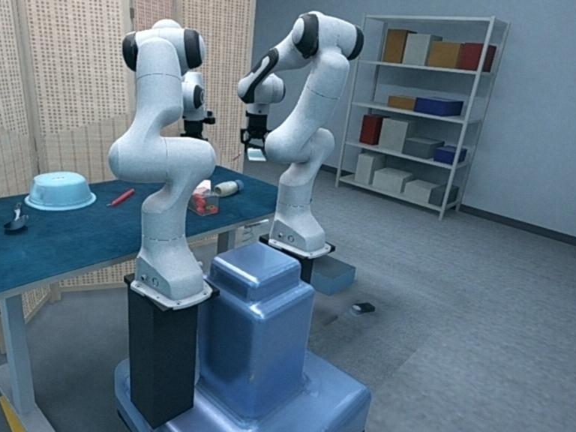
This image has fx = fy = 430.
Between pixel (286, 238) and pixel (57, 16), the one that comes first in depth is pixel (286, 238).
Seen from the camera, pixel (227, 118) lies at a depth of 2.8 metres.
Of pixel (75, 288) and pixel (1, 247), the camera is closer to pixel (1, 247).
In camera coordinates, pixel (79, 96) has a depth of 2.0 metres.
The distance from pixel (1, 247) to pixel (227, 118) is 1.8 metres.
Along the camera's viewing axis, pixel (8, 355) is 1.5 metres out.
